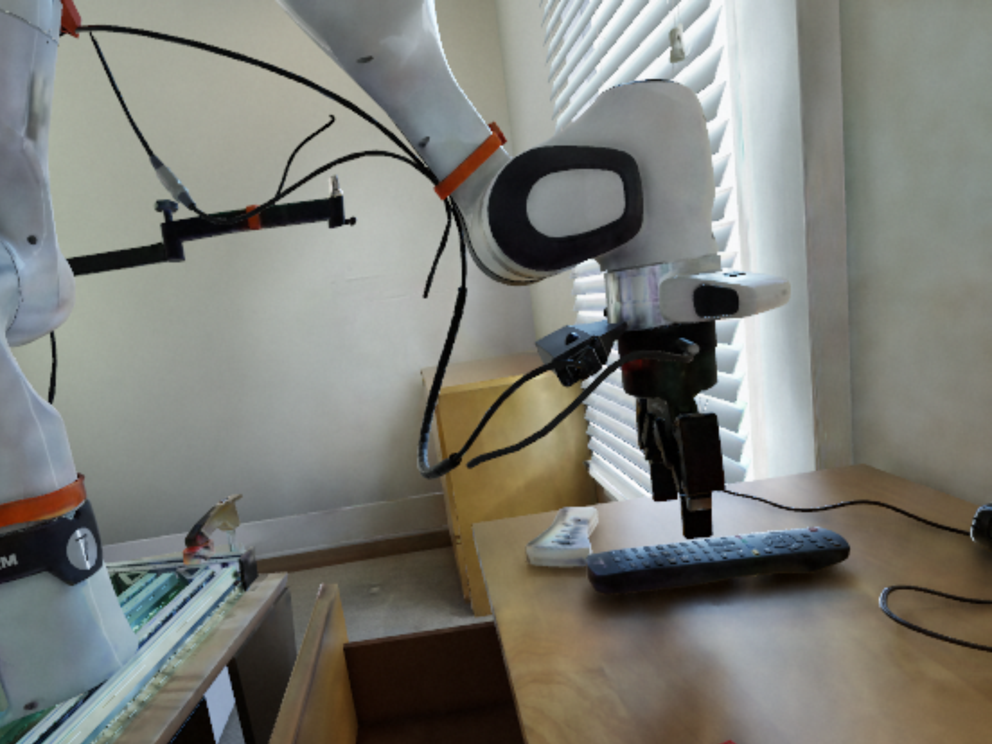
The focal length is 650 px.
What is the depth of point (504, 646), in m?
0.52
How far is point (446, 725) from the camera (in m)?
0.78
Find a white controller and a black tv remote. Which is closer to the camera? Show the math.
White controller: at (561, 532), depth: about 66.7 cm
Black tv remote: at (728, 561), depth: about 54.5 cm
Comparison: 54.5 < 66.7
Closer to the camera: black tv remote
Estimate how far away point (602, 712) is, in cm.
41.9
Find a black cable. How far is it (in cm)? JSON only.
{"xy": [886, 592], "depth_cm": 46.9}
